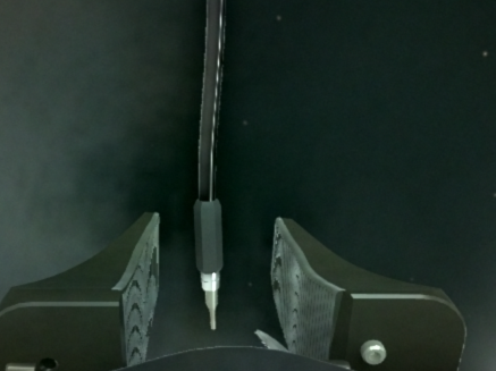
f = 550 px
Along the approach direction, how far must the gripper still advance to reach the point at (254, 182)?
=> 0.013 metres ahead.
With 0.03 metres more along my pointing direction, would I still be short of the point at (450, 115)?
=> no
How far is the point at (254, 182) displaced sideways from the gripper fingers?
=> Should be 0.014 metres right.
State the lateral offset of the point at (450, 115) with respect to the gripper tips.
=> Probably 0.073 metres right.
